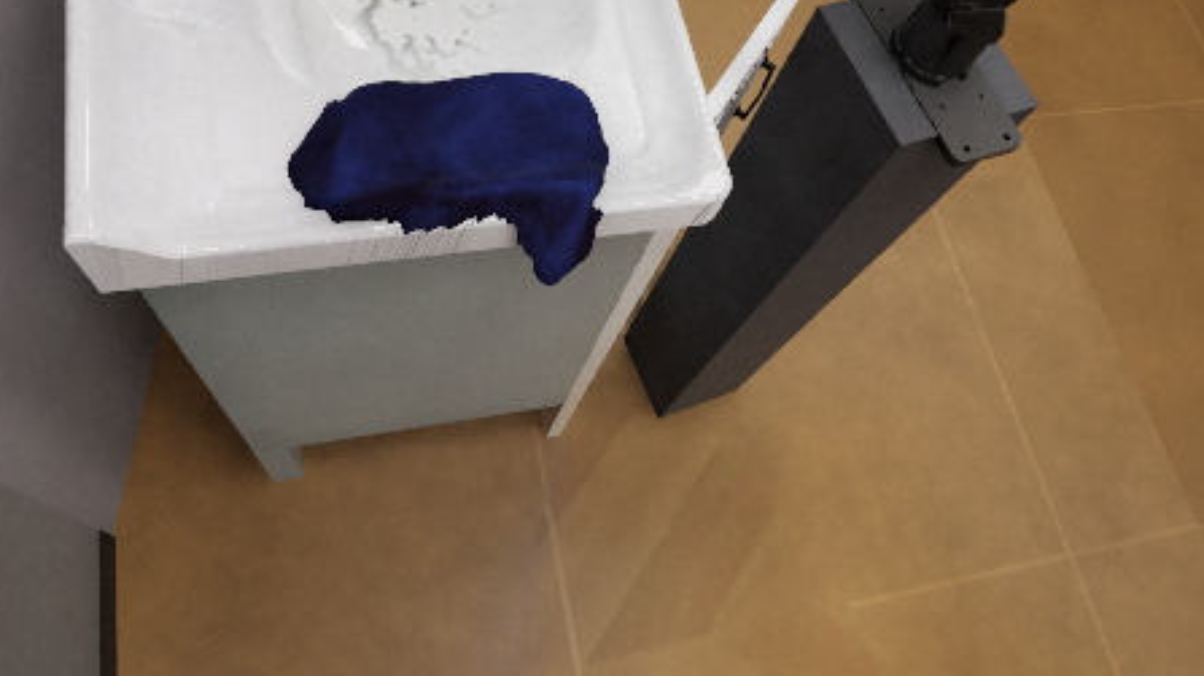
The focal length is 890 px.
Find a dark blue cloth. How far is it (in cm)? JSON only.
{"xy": [437, 168], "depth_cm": 63.3}
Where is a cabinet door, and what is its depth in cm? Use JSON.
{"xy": [728, 90], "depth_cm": 87.1}
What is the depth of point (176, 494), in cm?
122.2
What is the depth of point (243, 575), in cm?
119.7
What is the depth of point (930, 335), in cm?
152.9
